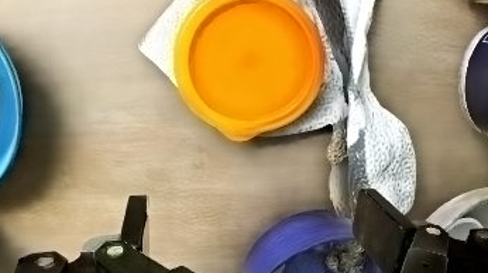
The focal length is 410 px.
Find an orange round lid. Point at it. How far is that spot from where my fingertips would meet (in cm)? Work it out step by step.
Where the fingertips would meet: at (251, 200), depth ~ 17.0 cm
Orange round lid: at (233, 66), depth ~ 20.8 cm
Ahead = object depth - fingertip depth = 20.8 - 17.0 = 3.8 cm
Right of the fingertips ~ -0.3 cm
Down from the fingertips ~ -6.5 cm
Straight-line distance = sqrt(ahead**2 + right**2 + down**2) = sqrt(3.8**2 + (-0.3)**2 + (-6.5)**2) = 7.5 cm
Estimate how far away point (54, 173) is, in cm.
25.4
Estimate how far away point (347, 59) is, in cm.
22.9
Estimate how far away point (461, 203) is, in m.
0.225
